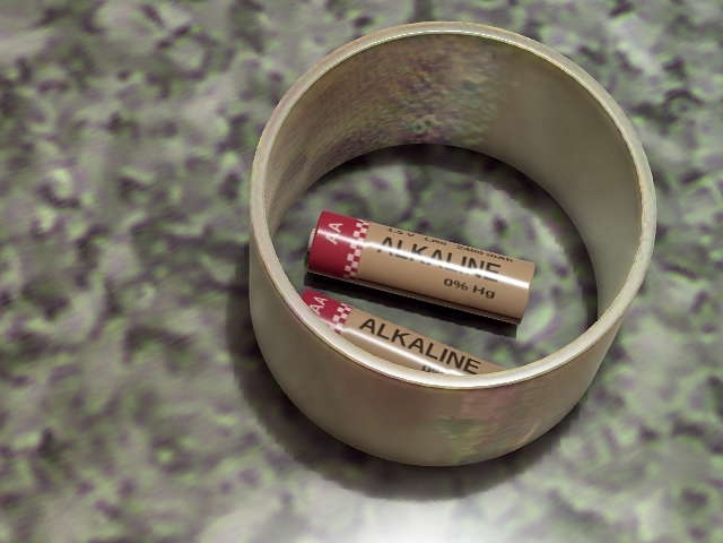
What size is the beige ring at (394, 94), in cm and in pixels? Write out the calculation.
Real size ≈ 9.4 cm
Edges: (453, 21), (453, 465)
Apparent size = 465 - 21 = 444 px
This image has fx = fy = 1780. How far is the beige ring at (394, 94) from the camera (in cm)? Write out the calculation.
Distance = focal length · real size / apparent size = 1780 · 9.4 / 444 = 37.7 cm
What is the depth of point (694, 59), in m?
0.432
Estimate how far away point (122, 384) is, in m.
0.390
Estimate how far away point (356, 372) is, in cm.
34.7
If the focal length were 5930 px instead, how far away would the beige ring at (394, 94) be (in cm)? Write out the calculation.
Distance = focal length · real size / apparent size = 5930 · 9.4 / 444 = 125.5 cm
